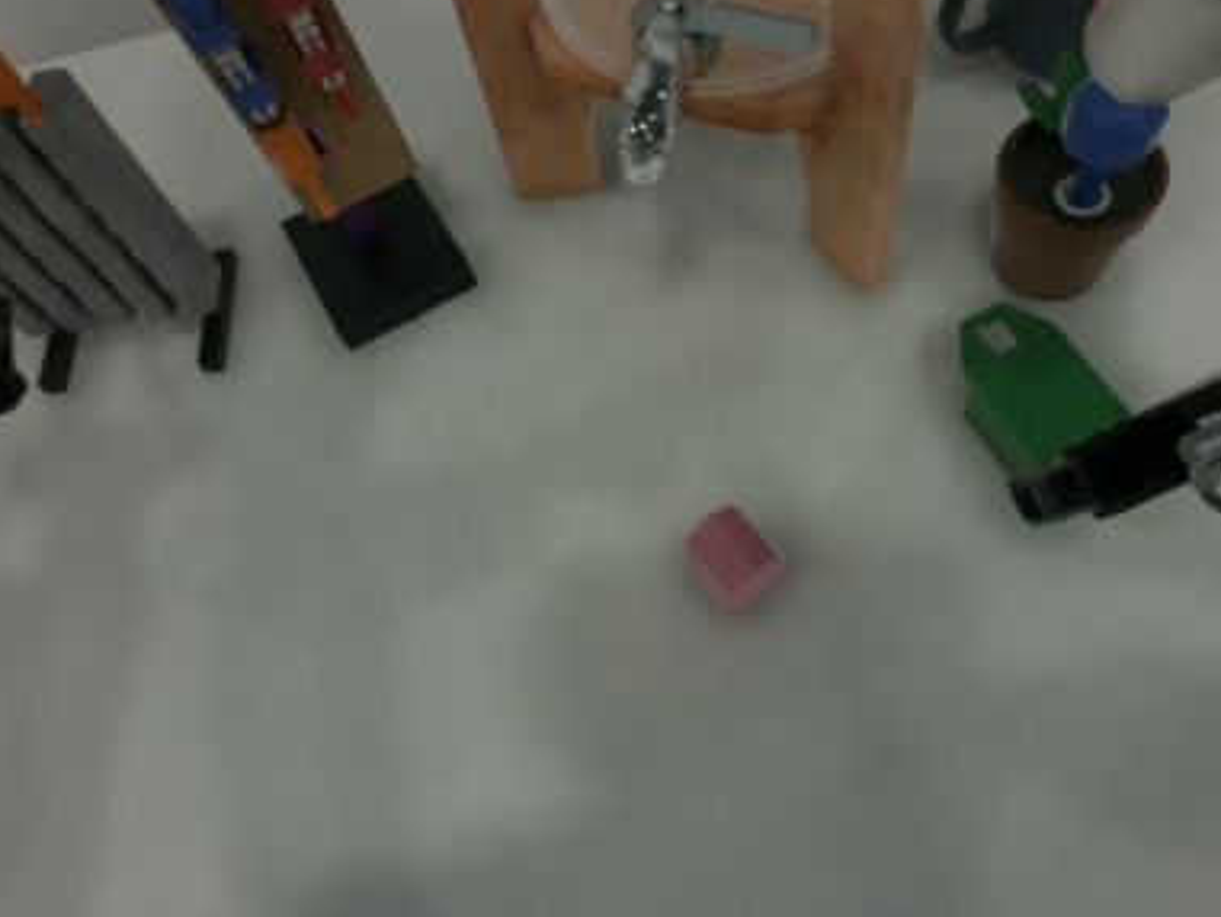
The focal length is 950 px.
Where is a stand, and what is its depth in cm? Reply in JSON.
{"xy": [389, 274], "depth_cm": 45.3}
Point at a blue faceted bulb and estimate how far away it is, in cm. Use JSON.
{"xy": [1094, 142], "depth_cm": 34.5}
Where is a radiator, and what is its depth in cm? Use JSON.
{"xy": [46, 149], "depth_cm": 35.9}
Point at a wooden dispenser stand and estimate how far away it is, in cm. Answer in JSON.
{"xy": [873, 75], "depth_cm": 33.1}
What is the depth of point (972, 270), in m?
0.44
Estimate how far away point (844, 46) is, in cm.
33.5
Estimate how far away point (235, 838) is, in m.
0.37
